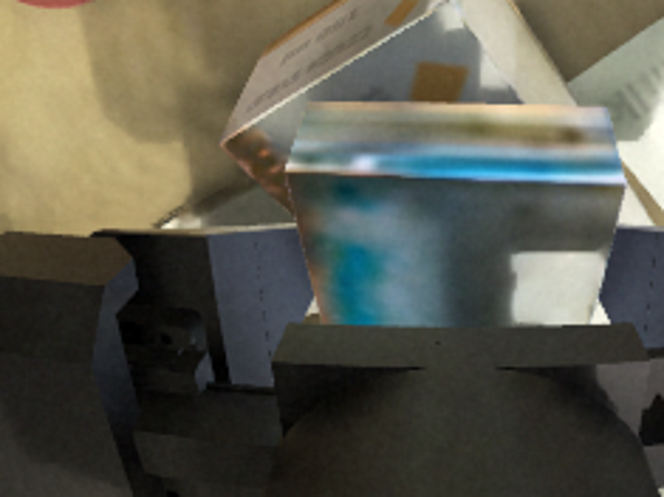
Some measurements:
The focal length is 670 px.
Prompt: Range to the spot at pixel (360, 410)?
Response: roughly 79 mm

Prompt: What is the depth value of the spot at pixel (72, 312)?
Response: roughly 102 mm

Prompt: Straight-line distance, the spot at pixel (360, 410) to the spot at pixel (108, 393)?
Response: roughly 46 mm

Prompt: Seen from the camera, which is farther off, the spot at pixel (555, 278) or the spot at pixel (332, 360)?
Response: the spot at pixel (555, 278)

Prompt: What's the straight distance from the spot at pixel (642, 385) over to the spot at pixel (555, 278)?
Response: roughly 80 mm

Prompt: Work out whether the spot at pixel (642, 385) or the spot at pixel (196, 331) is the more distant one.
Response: the spot at pixel (196, 331)

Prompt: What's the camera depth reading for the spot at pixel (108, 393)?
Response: roughly 103 mm

